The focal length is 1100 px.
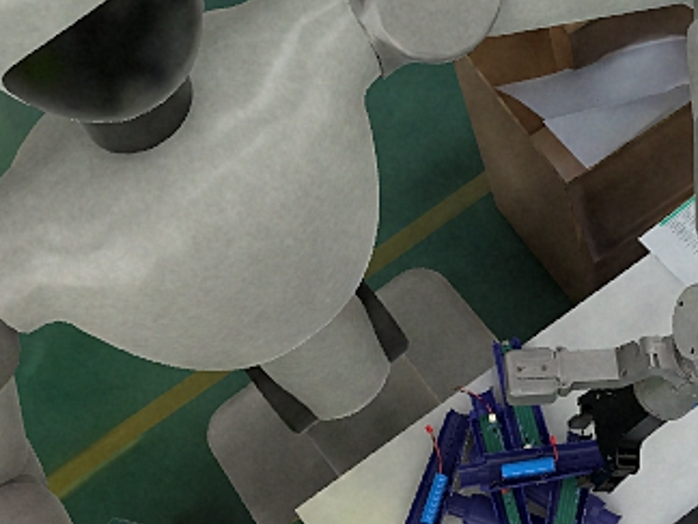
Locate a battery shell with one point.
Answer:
(552, 466)

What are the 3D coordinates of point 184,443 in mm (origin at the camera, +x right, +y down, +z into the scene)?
(-314, 346, 2112)

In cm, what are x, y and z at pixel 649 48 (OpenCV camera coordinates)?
(51.0, -36.2, 183.5)

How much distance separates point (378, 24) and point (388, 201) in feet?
4.80

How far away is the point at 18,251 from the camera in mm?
771

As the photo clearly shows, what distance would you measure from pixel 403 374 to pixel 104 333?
70.7cm

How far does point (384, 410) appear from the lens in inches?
56.74

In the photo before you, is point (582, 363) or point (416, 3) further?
point (582, 363)

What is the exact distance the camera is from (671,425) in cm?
109.9

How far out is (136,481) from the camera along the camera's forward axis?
209.9 cm

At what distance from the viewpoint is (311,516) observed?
1.16 metres

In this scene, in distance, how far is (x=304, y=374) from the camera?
41.78 inches

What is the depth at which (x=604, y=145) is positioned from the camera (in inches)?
62.38

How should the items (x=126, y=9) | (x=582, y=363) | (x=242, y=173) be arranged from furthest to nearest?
1. (x=582, y=363)
2. (x=242, y=173)
3. (x=126, y=9)

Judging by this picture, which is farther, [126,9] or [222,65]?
[222,65]

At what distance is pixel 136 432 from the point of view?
2.15 meters

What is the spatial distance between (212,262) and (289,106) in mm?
122

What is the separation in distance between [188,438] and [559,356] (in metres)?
1.34
